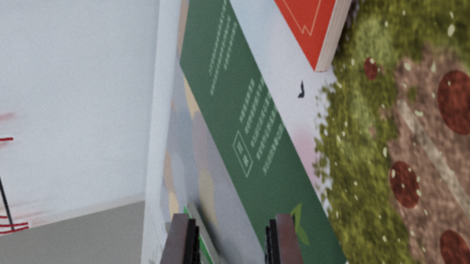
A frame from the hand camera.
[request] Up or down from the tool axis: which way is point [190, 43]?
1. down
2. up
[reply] 1
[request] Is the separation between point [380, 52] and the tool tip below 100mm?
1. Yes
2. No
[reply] 1
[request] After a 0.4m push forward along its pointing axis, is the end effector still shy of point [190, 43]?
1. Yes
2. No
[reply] 2
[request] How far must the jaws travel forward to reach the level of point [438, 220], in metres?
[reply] 0.012m
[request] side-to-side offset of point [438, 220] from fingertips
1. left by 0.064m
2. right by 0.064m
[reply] 2
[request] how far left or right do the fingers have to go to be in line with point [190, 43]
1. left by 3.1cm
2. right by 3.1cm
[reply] 1
